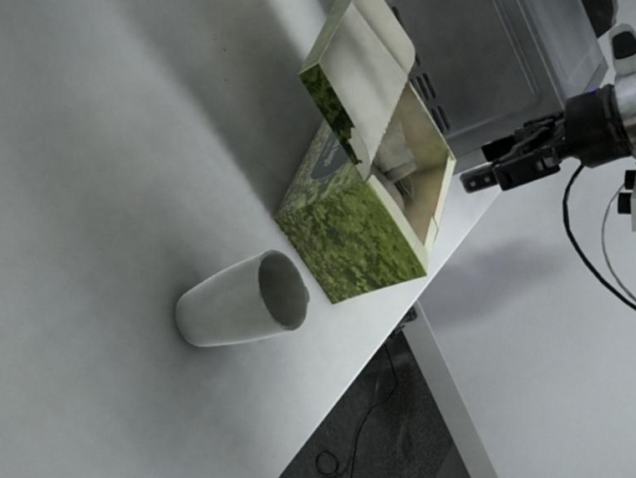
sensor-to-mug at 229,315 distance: 0.667 m.
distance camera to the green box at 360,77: 0.906 m.
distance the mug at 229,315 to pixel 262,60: 0.415 m.
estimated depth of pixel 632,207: 0.783 m.
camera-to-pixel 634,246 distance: 2.609 m.
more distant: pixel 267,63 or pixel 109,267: Pixel 267,63.
